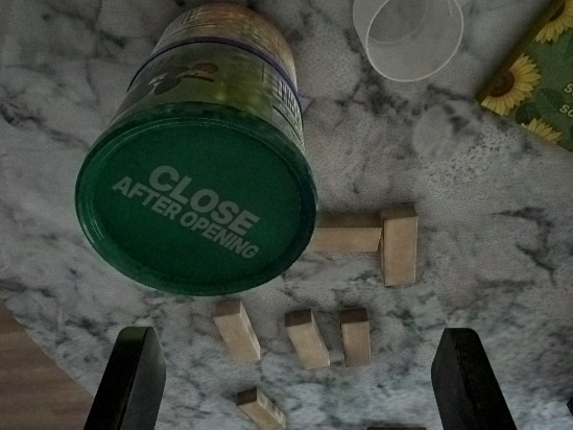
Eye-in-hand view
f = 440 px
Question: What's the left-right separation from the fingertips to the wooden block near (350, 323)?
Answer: right: 51mm

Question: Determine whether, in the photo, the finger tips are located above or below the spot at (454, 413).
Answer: above

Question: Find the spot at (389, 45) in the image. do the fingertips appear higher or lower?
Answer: lower

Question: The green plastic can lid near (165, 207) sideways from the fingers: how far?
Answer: left: 47mm

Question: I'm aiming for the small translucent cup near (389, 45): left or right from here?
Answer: right

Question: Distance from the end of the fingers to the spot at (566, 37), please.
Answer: 237mm

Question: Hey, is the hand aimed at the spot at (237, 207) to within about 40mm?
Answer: yes

